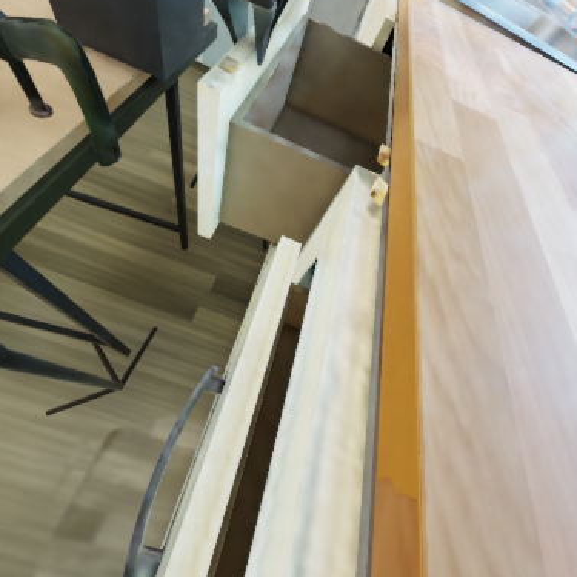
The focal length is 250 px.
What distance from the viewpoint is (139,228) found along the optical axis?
1042mm

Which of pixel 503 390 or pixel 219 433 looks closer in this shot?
pixel 503 390

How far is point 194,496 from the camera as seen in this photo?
0.390ft

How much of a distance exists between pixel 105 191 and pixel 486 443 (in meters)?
1.435

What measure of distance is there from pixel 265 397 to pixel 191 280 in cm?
89.5

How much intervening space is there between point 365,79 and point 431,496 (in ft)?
1.908

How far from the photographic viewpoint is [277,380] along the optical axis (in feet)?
0.821

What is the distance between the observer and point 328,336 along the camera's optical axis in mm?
129

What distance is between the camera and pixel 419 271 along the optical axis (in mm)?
127

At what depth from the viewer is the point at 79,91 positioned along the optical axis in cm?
21.3

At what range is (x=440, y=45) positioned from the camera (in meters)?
0.319

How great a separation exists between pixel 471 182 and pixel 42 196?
38.7 cm

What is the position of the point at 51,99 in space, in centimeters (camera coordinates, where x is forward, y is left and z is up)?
(25.3, 27.4, 21.6)

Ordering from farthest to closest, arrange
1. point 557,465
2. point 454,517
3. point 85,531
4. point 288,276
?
point 85,531, point 288,276, point 557,465, point 454,517

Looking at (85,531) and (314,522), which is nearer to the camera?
(314,522)

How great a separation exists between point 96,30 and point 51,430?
0.977 m

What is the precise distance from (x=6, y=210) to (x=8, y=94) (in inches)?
5.62

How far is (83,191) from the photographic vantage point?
1025 millimetres

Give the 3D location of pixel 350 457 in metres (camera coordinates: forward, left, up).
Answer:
(0.108, -0.024, -0.072)

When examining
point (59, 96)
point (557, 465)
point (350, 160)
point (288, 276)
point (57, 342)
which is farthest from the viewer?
point (57, 342)

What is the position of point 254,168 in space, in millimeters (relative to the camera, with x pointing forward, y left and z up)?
(262, 41, 130)

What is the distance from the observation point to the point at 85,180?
1049mm

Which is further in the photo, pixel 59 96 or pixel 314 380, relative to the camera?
pixel 59 96
